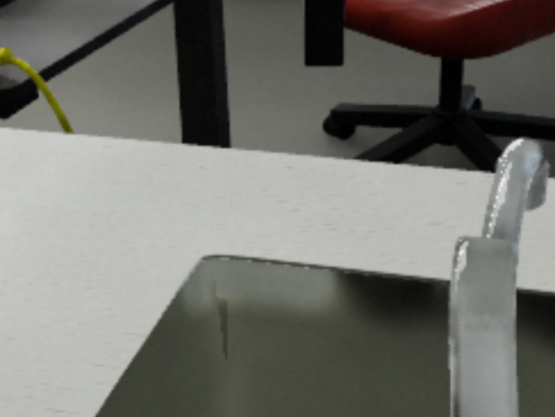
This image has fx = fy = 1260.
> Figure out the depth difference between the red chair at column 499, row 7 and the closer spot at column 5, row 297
approximately 182.3 cm
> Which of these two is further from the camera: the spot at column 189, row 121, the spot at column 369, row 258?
the spot at column 189, row 121
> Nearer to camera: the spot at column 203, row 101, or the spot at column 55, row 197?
the spot at column 55, row 197
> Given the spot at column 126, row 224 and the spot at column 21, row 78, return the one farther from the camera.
the spot at column 21, row 78
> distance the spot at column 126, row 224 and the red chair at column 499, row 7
approximately 187.1 cm
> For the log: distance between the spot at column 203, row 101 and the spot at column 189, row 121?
approximately 5.6 cm
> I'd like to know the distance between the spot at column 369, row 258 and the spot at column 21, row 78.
approximately 60.9 cm
